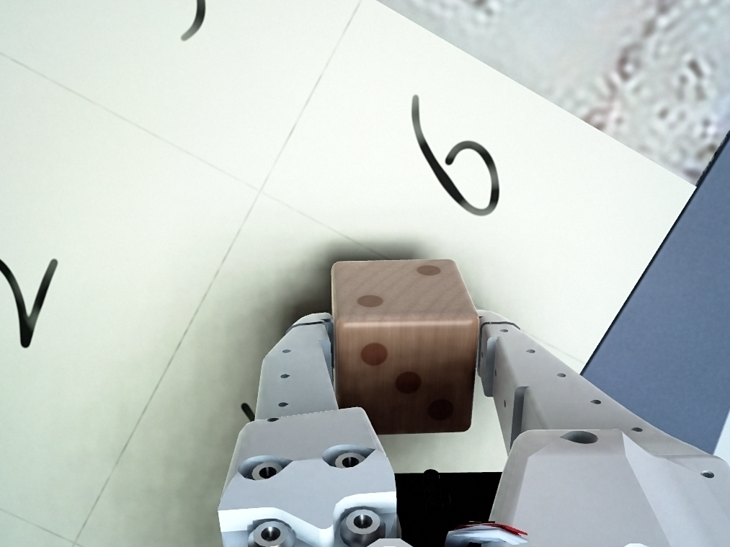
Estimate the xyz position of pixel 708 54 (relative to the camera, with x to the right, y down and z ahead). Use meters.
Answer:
(0.092, -0.059, 0.194)

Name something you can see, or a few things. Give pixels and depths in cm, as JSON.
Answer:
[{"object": "wooden cube", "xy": [414, 377], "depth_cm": 14.9}]

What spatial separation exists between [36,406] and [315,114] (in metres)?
0.11

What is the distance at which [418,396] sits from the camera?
15.1 centimetres

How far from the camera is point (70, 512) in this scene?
0.21 m

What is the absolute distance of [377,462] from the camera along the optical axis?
0.09m

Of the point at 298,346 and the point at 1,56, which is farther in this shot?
the point at 1,56

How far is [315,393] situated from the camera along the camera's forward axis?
12.5cm

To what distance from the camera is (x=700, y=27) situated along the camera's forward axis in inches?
7.58

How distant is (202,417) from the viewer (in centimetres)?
20.4

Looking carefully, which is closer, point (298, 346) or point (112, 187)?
point (298, 346)

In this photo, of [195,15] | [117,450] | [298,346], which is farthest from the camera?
[117,450]

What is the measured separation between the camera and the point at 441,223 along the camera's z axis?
0.20 meters

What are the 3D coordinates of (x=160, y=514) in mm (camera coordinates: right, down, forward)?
(-59, 70, 209)

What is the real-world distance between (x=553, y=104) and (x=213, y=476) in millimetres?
140

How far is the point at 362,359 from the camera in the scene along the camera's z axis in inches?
5.75

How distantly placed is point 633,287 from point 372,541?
5.82 inches

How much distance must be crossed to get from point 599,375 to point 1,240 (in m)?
0.17
